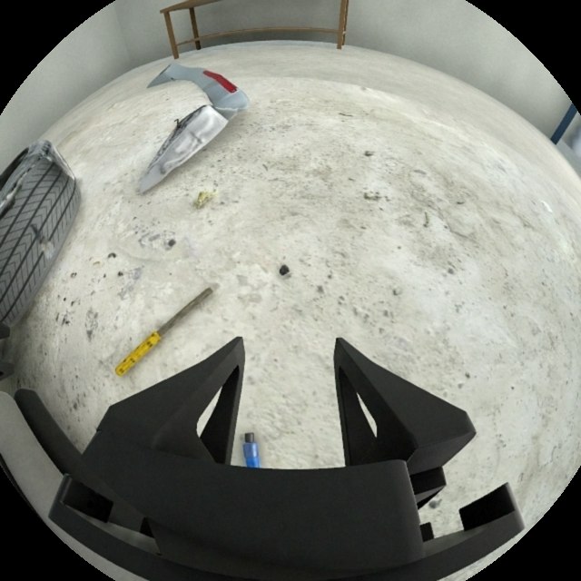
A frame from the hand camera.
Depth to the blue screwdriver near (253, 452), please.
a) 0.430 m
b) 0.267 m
b
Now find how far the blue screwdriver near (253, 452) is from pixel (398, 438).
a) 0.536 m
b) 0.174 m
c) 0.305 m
c
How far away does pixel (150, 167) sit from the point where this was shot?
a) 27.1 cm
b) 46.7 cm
b
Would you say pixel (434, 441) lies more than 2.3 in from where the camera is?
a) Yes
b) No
b
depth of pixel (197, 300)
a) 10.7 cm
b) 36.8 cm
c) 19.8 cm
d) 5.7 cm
b
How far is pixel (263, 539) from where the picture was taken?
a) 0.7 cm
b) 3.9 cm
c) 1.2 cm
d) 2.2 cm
d
